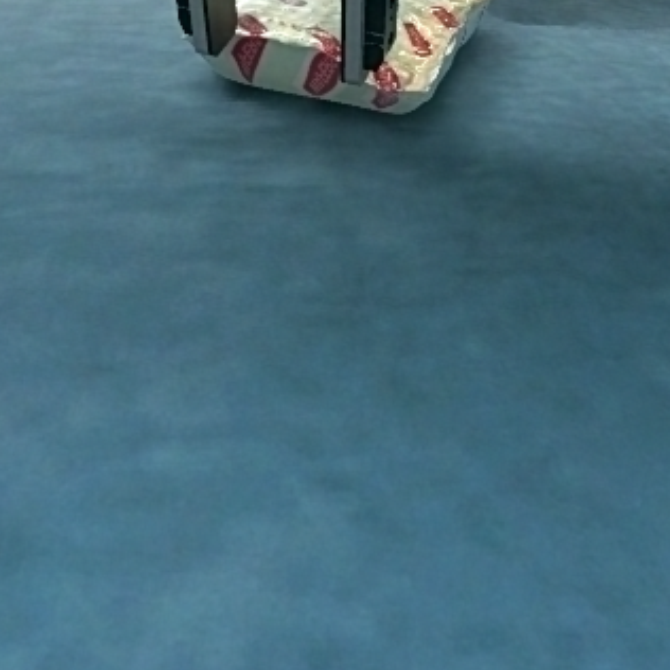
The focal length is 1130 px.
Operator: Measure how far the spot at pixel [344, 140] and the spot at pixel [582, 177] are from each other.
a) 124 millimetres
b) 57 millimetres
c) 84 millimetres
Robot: c
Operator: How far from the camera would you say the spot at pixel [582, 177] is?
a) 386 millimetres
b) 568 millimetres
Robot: a
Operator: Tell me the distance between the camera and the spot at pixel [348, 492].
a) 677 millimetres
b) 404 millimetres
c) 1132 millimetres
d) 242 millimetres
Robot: d
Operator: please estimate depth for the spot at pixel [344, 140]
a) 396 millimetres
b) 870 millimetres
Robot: a
